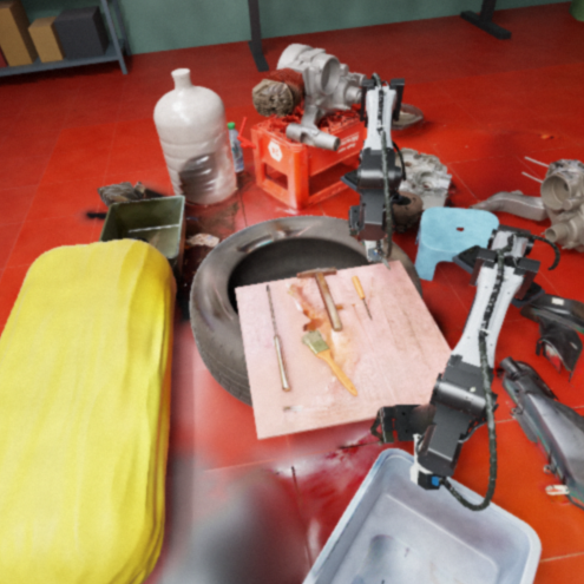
How far does the camera sit from the yellow sack seen at x=100, y=326?

99.5 cm

Given the pink board seen at x=414, y=343 and the large water jug seen at x=181, y=136, return the one closer to the camera.

the pink board

please estimate depth for the grey scooter engine seen at x=284, y=96

151.3 cm

Camera-to-grey engine crankcase seen at x=564, y=185 range?

152.5 cm

Checking: how far is the surface at x=214, y=441 from my camera right now?

106.8 cm

